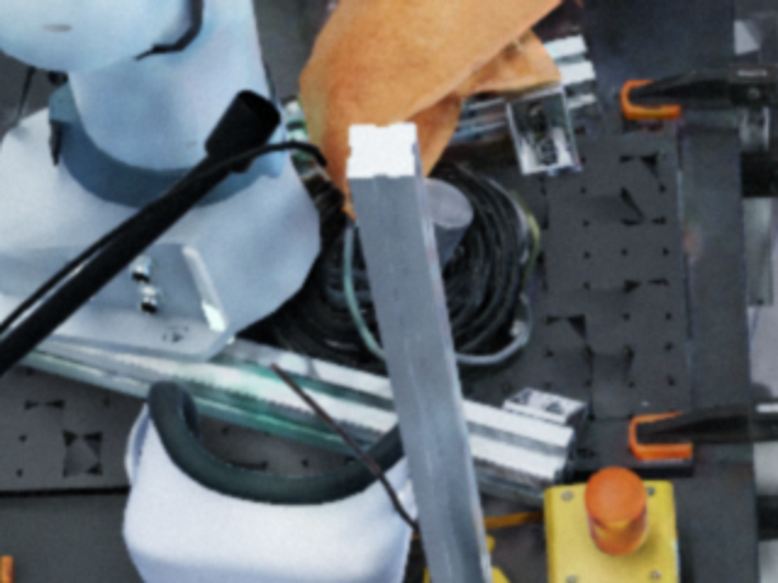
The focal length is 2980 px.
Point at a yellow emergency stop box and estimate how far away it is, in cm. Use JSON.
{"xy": [618, 569], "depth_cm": 173.8}
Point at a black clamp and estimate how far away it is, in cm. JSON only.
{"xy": [737, 91], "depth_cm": 194.8}
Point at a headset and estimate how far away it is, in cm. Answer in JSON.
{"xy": [245, 567], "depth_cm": 167.2}
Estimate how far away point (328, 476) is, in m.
1.681
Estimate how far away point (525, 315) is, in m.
1.876
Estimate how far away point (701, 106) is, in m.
1.962
